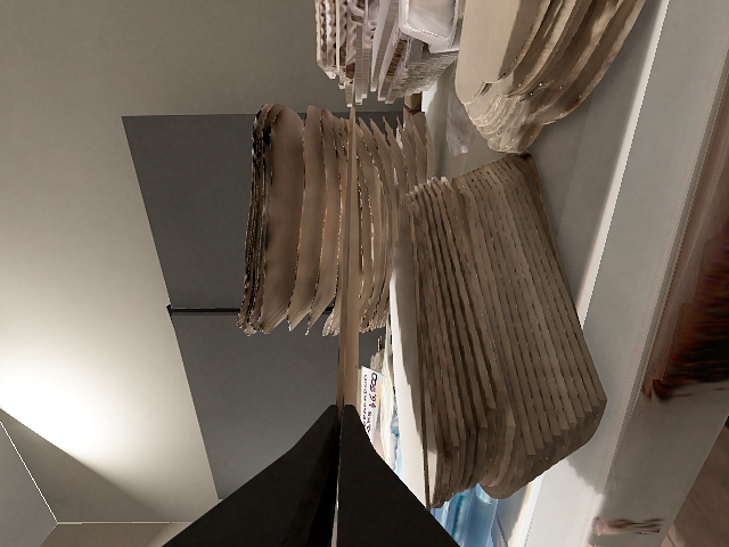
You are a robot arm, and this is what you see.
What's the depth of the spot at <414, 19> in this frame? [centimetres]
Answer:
29.2 centimetres
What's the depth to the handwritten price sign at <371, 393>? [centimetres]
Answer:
48.8 centimetres
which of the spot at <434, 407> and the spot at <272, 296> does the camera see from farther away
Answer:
The spot at <272, 296>
